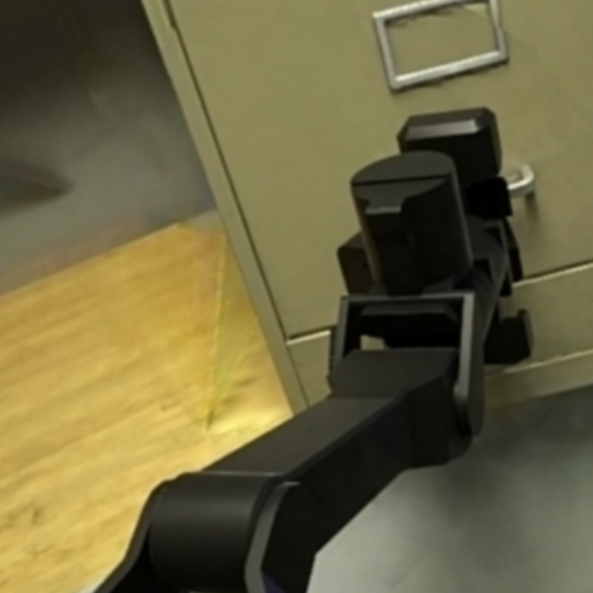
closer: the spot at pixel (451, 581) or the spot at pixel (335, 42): The spot at pixel (335, 42)
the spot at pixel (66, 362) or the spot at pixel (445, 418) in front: The spot at pixel (445, 418)
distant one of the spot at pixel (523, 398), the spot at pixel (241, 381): The spot at pixel (241, 381)
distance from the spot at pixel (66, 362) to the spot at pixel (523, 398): 561 mm
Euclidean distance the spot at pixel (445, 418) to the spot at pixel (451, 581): 591 mm
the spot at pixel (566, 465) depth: 947 mm
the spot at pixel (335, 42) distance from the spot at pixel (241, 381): 425 mm
